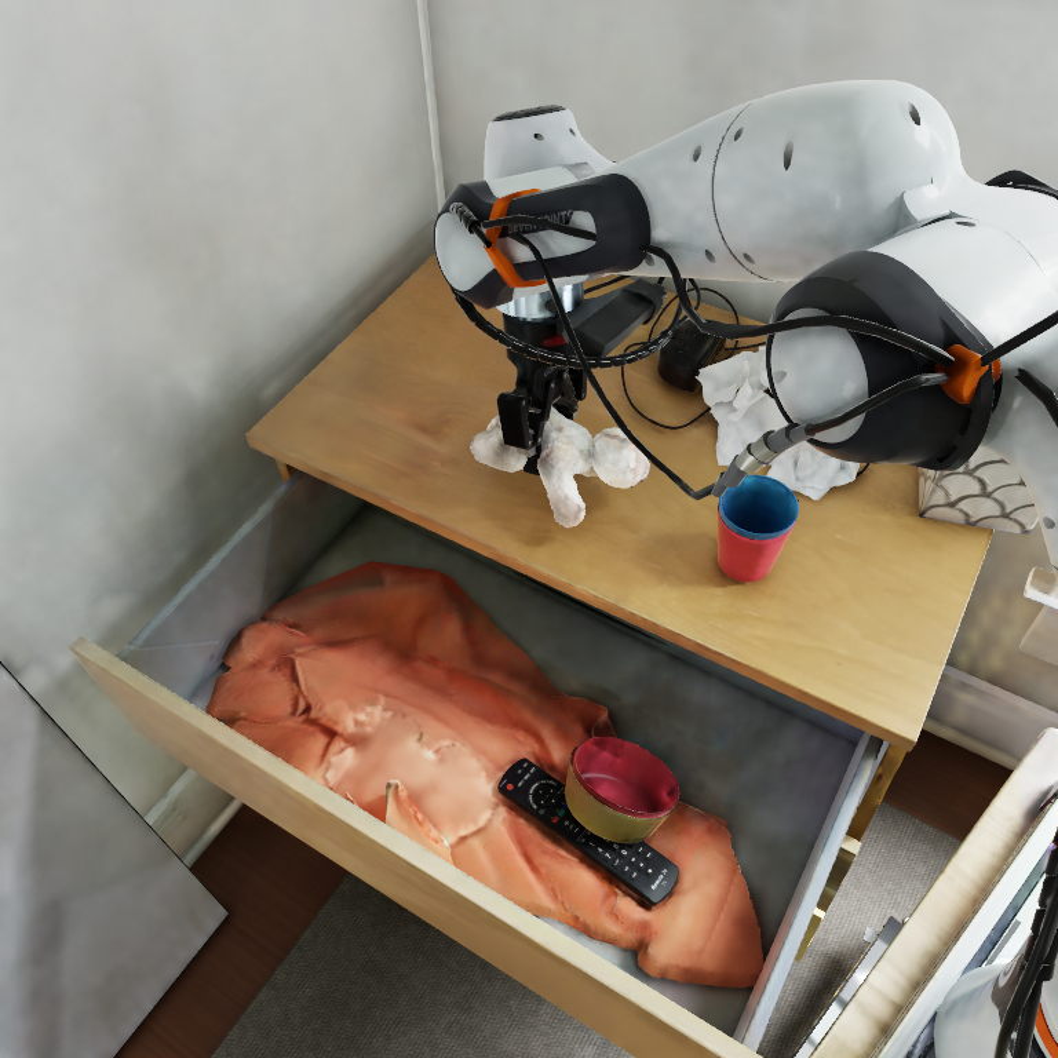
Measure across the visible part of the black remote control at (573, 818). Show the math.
True size: about 21.6 cm
Edge pixels: (507, 769), (671, 891)
Size in pixels = sqrt((671 - 507)^2 + (891 - 769)^2) = 204 px
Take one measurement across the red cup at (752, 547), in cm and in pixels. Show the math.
True size: about 6.2 cm
Edge pixels: (717, 538), (779, 554)
Size in pixels = sqrt((779 - 717)^2 + (554 - 538)^2) = 64 px
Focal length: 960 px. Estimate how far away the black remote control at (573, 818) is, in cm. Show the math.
Distance = focal length * true size / size in pixels = 960 * 21.6 / 204 = 101.6 cm
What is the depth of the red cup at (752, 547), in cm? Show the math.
Distance = focal length * true size / size in pixels = 960 * 6.2 / 64 = 93.0 cm
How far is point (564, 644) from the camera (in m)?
1.213
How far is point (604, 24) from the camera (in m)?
1.121
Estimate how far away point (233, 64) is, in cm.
101.1
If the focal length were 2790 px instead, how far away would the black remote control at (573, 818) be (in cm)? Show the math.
Distance = focal length * true size / size in pixels = 2790 * 21.6 / 204 = 295.4 cm
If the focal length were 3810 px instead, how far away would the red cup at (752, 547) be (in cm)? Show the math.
Distance = focal length * true size / size in pixels = 3810 * 6.2 / 64 = 369.1 cm
